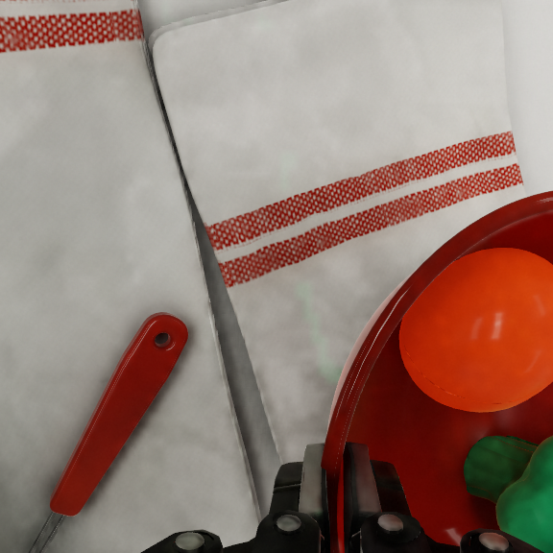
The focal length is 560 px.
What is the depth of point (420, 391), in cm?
20.3
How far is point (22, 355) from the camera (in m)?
0.184
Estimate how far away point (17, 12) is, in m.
0.172
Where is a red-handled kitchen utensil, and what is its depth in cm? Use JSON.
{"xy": [99, 451], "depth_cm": 19.0}
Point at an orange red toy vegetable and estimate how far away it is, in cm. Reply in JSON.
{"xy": [457, 349], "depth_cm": 15.5}
